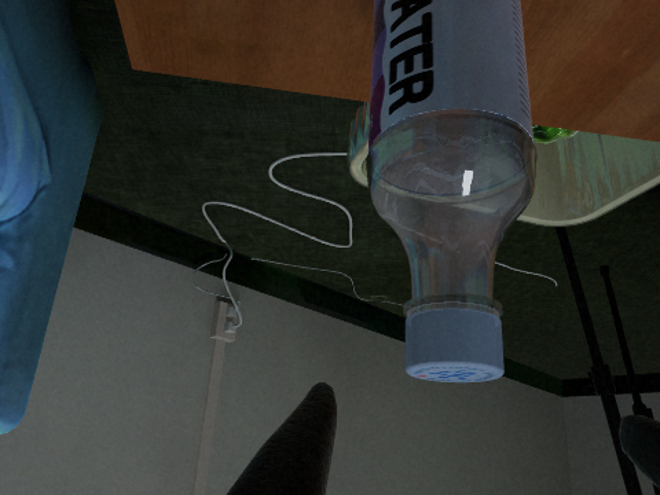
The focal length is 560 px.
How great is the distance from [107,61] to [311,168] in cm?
50.9

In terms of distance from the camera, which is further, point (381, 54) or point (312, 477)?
point (381, 54)

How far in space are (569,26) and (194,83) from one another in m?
0.892

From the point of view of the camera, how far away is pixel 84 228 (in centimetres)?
152.1

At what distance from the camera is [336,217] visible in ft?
5.225

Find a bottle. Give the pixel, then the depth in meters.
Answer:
[462, 211], 0.193 meters

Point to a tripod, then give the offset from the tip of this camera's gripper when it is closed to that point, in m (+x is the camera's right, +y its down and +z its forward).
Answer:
[597, 378], offset (0.456, 0.198, 0.890)

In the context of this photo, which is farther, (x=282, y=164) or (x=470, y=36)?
(x=282, y=164)

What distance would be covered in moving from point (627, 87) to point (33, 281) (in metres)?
0.735

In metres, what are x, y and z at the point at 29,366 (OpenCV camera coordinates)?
(-0.425, 0.168, 0.784)

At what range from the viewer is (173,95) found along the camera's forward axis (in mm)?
1120

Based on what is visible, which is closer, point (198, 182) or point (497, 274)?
point (198, 182)

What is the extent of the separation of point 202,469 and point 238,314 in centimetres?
45.6

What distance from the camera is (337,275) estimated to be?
2.033m

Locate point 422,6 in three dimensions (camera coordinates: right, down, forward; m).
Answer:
(0.036, -0.094, 0.218)

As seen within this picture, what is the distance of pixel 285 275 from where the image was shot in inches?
79.73

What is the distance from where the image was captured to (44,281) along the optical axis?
2.623ft

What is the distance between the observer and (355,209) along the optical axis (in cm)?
153.8

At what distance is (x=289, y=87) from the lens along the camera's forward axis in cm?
36.5
